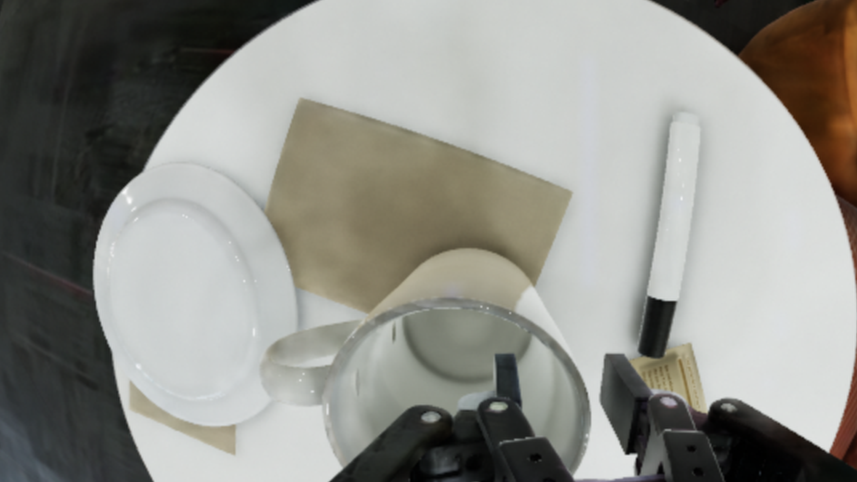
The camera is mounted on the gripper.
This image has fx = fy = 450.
Estimate how far the surface at 308,52 sits to the left or right of the gripper tips. Tell me briefly.
5.1 in left, more or less.
Estimate how far the white plate at 205,273 sits to the left or right of the gripper tips. Tell me briefly.
7.8 in left, more or less.
Estimate how far the brown rectangular sheet at 350,247 sits to the left or right of the gripper tips. Tell me briefly.
4.1 in left, more or less.
Estimate how far the white marker at 675,231 sits to the left or right of the gripper tips. Tell me briefly.
3.1 in right, more or less.
